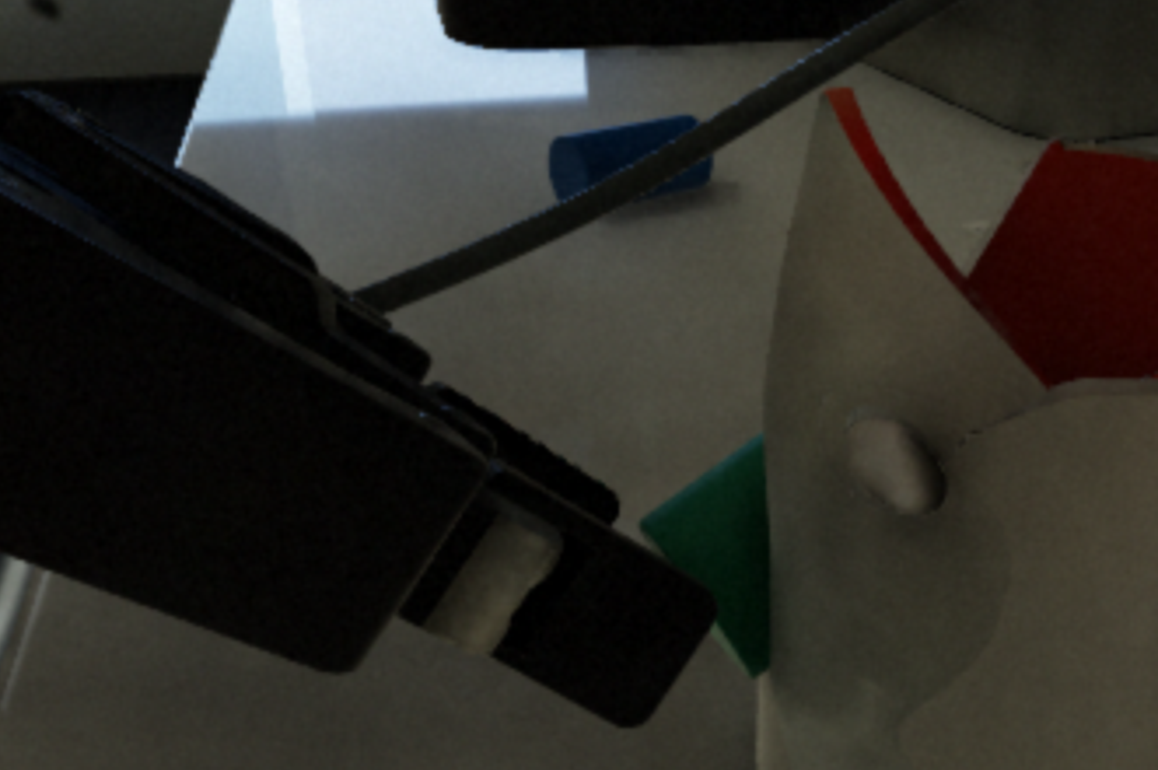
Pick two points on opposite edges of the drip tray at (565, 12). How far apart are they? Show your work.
True size ≈ 13.4 cm
Opposite edges: (434, 1), (647, 28)
Apparent size = sqrt((647 - 434)^2 + (28 - 1)^2) = 215 px
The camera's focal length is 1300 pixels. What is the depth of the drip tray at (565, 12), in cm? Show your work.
Depth = focal length * true size / apparent size = 1300 * 13.4 / 215 = 81.0 cm
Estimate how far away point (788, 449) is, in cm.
16.8
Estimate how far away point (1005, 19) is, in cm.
61.6
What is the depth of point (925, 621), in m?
0.165
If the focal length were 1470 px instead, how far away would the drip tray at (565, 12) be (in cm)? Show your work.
Depth = focal length * true size / apparent size = 1470 * 13.4 / 215 = 91.6 cm
